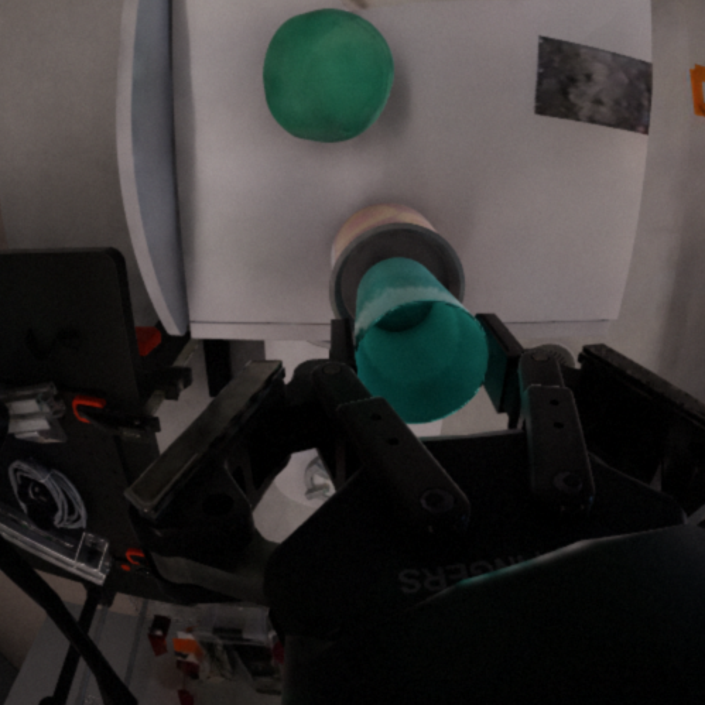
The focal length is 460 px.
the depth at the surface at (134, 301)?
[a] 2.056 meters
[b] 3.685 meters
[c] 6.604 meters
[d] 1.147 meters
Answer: d
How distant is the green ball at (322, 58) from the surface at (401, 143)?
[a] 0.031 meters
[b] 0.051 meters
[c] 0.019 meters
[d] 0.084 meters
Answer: d
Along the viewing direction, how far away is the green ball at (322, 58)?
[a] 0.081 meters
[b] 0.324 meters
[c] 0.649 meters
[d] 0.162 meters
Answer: d
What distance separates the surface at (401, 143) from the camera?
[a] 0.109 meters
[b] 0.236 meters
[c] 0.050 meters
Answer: b
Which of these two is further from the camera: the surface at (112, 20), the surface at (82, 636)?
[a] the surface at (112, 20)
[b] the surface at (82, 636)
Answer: a
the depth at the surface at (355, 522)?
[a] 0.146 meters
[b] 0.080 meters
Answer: b
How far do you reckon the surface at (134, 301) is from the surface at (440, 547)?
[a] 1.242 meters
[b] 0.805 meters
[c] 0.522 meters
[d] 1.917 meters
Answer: a
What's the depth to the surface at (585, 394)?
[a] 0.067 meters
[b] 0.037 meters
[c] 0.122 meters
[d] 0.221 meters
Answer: c
